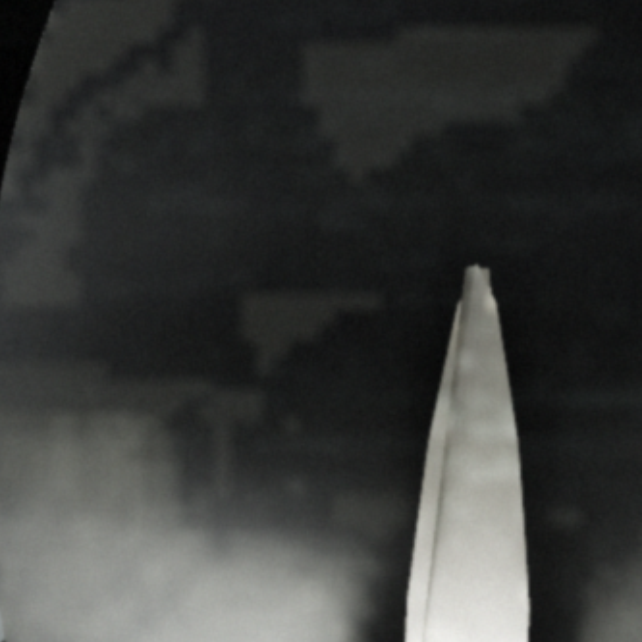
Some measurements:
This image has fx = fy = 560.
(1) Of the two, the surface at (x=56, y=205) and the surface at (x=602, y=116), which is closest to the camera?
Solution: The surface at (x=602, y=116), I think.
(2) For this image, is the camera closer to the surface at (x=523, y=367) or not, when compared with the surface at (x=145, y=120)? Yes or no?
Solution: yes
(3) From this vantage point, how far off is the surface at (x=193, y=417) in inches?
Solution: 3.8 inches from the camera.
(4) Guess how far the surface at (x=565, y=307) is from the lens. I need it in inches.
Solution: It's about 3.3 inches away.
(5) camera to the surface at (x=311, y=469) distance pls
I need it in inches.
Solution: I'd say 3.6 inches.
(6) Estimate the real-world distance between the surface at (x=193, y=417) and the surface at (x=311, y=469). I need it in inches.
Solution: approx 0.9 inches
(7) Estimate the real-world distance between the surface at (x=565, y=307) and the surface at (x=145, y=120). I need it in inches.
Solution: Roughly 3.5 inches in a straight line.
